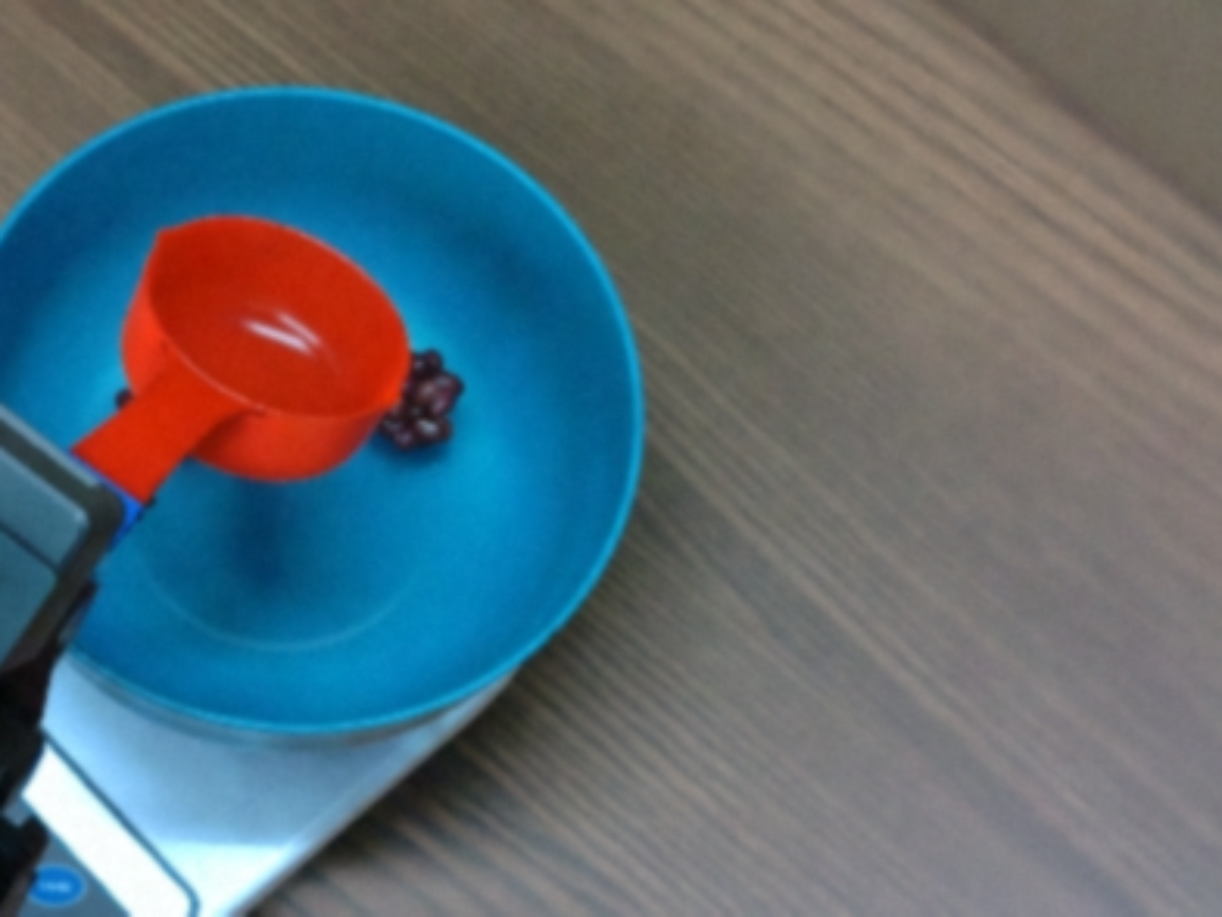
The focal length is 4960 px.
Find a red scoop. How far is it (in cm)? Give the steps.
Location: (216, 350)
Edge pixels: (169, 227), (267, 480)
Apparent size = √((267 − 169)² + (480 − 227)²) = 271 px
True size ≈ 6.4 cm
Depth = focal length × true size / apparent size = 4960 × 6.4 / 271 = 117.1 cm
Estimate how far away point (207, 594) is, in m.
1.233
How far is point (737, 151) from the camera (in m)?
1.341
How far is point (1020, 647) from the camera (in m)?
1.293
